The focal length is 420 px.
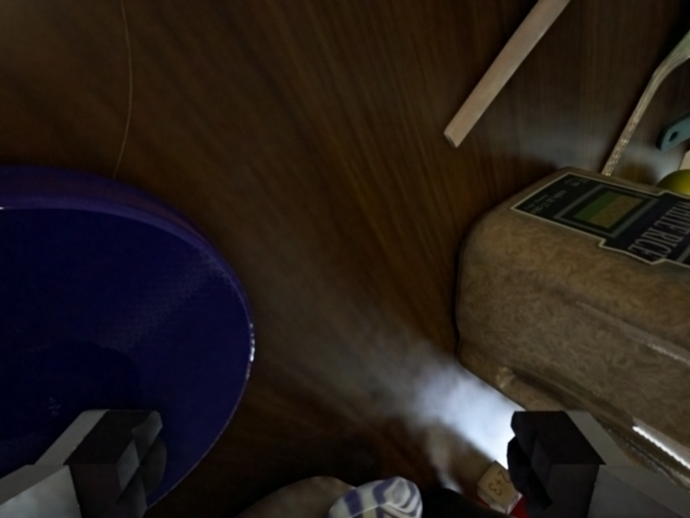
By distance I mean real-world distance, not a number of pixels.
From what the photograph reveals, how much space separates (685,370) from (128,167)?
0.169 metres

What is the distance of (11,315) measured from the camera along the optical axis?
0.240ft

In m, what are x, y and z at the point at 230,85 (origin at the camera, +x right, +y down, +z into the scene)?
(-0.027, -0.041, 0.097)

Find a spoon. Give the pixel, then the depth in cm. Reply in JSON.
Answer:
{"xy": [501, 65], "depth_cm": 15.2}

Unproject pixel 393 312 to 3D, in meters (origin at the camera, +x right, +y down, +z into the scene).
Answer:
(0.021, 0.023, 0.180)

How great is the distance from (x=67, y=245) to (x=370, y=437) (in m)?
0.178

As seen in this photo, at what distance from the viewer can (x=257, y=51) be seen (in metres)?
0.098

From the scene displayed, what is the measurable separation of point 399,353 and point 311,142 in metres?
0.117

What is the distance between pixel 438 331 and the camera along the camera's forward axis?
0.214 metres

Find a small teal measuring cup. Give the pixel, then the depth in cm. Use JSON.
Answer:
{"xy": [678, 129], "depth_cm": 31.2}

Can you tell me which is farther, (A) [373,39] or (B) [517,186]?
(B) [517,186]

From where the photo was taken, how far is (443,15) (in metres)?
0.131

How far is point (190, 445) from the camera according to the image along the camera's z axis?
0.370 feet

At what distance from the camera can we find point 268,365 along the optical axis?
143 mm

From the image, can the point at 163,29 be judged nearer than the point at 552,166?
Yes

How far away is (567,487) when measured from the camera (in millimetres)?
75

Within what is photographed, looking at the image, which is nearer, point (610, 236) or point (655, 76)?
point (610, 236)

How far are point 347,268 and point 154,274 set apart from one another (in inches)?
2.92

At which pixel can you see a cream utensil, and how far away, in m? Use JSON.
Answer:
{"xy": [678, 57], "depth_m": 0.254}

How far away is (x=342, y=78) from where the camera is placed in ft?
0.382
